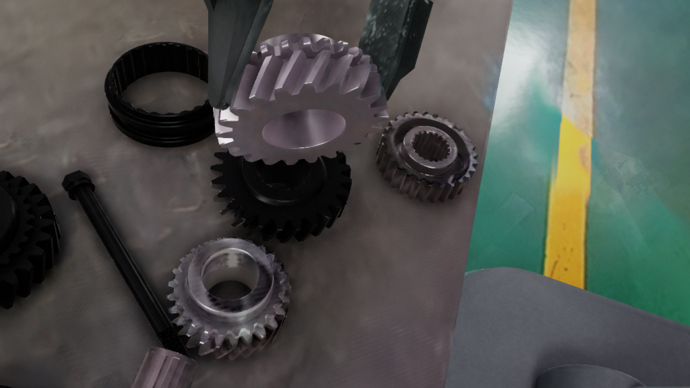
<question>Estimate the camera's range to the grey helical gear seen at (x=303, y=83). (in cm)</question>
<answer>The camera is 16.3 centimetres from the grey helical gear seen at (x=303, y=83).</answer>
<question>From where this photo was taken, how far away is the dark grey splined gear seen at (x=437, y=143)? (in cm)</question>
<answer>32.5 centimetres, roughly.</answer>
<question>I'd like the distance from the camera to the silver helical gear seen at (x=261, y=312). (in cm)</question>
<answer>It's 23.2 centimetres away.</answer>
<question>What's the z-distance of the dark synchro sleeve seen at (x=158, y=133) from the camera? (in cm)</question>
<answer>Maybe 29.6 centimetres.</answer>
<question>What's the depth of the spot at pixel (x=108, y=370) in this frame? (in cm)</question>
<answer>Roughly 22.8 centimetres.</answer>
